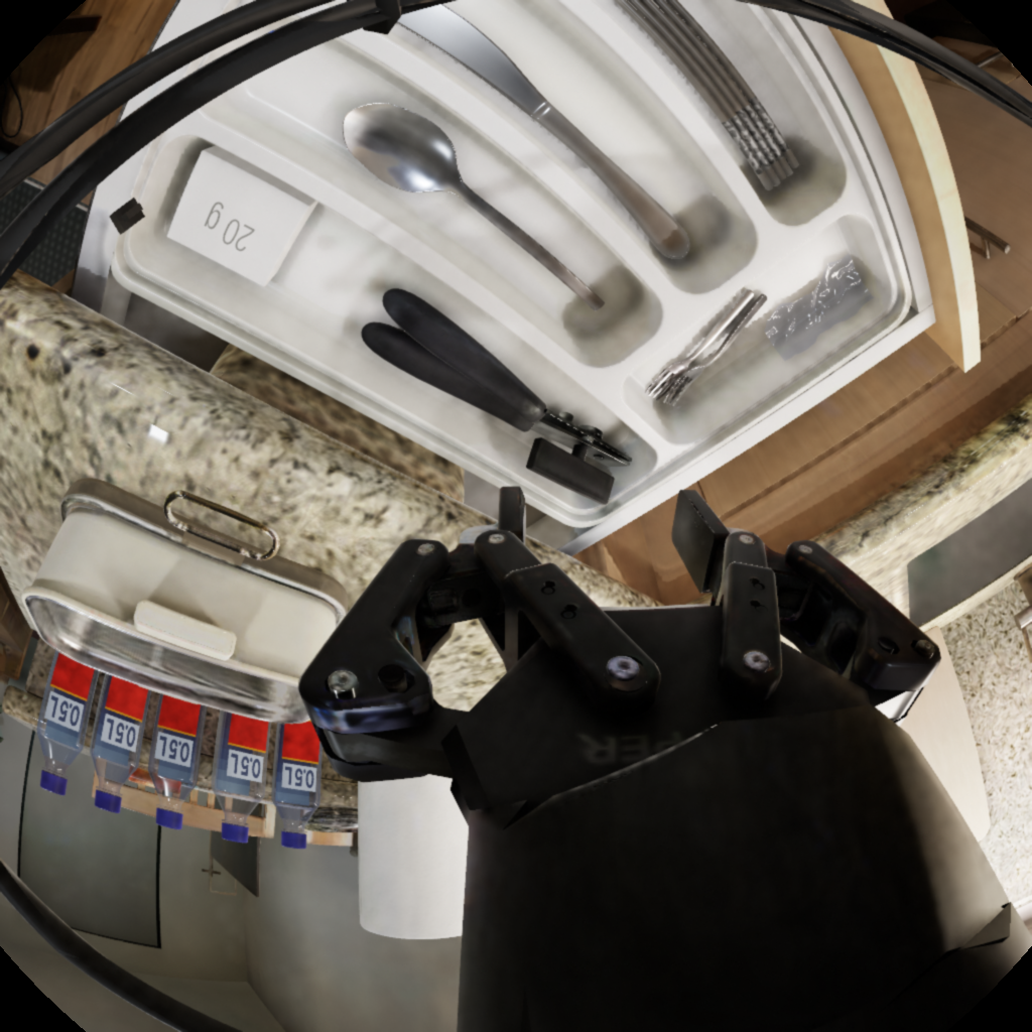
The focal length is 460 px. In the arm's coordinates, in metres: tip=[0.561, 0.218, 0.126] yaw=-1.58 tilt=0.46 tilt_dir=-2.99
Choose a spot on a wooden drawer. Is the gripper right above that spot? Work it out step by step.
Wooden drawer: at (932, 216)
Where the gripper would land: (560, 351)
Gap right in the image: about 0.186 m
Gap up in the image: about 0.127 m
Image right, in the arm's axes = (cos(yaw), sin(yaw)) = (cos(-1.58), sin(-1.58)) = (-0.009, -1.000)
Image up, in the arm's axes = (-sin(yaw), cos(yaw)) = (1.000, -0.009)
Move = gap right * image right + gap up * image up = 0.186 * (-0.009, -1.000) + 0.127 * (1.000, -0.009) = (0.125, -0.187) m
Target = tip + move = (0.561, 0.218) + (0.125, -0.187) = (0.686, 0.031) m
Length of the move = sqrt(0.125^2 + (-0.187)^2) = 0.225 m
Lined up (within 0.02 m)? 0.225 >= 0.02, so no
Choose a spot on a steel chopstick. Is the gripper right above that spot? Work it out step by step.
Steel chopstick: at (751, 112)
Where the gripper would land: (560, 351)
Gap right in the image: about 0.094 m
Gap up in the image: about 0.142 m
Image right, in the arm's axes = (cos(yaw), sin(yaw)) = (cos(-1.58), sin(-1.58)) = (-0.009, -1.000)
Image up, in the arm's axes = (-sin(yaw), cos(yaw)) = (1.000, -0.009)
Move = gap right * image right + gap up * image up = 0.094 * (-0.009, -1.000) + 0.142 * (1.000, -0.009) = (0.141, -0.095) m
Target = tip + move = (0.561, 0.218) + (0.141, -0.095) = (0.702, 0.123) m
Length of the move = sqrt(0.141^2 + (-0.095)^2) = 0.170 m
Lined up (within 0.02 m)? 0.170 >= 0.02, so no
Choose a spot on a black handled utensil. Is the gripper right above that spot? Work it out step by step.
Black handled utensil: at (454, 354)
Where the gripper would land: (560, 351)
Gap right in the image: about -0.057 m
Gap up in the image: about -0.007 m
Image right, in the arm's axes = (cos(yaw), sin(yaw)) = (cos(-1.58), sin(-1.58)) = (-0.009, -1.000)
Image up, in the arm's axes = (-sin(yaw), cos(yaw)) = (1.000, -0.009)
Move = gap right * image right + gap up * image up = -0.057 * (-0.009, -1.000) + (-0.007) * (1.000, -0.009) = (-0.006, 0.057) m
Target = tip + move = (0.561, 0.218) + (-0.006, 0.057) = (0.555, 0.275) m
Length of the move = sqrt((-0.006)^2 + 0.057^2) = 0.057 m
Lined up (within 0.02 m)? 0.057 >= 0.02, so no
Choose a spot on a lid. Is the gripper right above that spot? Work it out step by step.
Lid: at (192, 538)
Where the gripper would land: (560, 351)
Gap right in the image: about -0.191 m
Gap up in the image: about -0.028 m
Image right, in the arm's axes = (cos(yaw), sin(yaw)) = (cos(-1.58), sin(-1.58)) = (-0.009, -1.000)
Image up, in the arm's axes = (-sin(yaw), cos(yaw)) = (1.000, -0.009)
Move = gap right * image right + gap up * image up = -0.191 * (-0.009, -1.000) + (-0.028) * (1.000, -0.009) = (-0.026, 0.191) m
Target = tip + move = (0.561, 0.218) + (-0.026, 0.191) = (0.535, 0.409) m
Length of the move = sqrt((-0.026)^2 + 0.191^2) = 0.193 m
Lined up (within 0.02 m)? 0.193 >= 0.02, so no
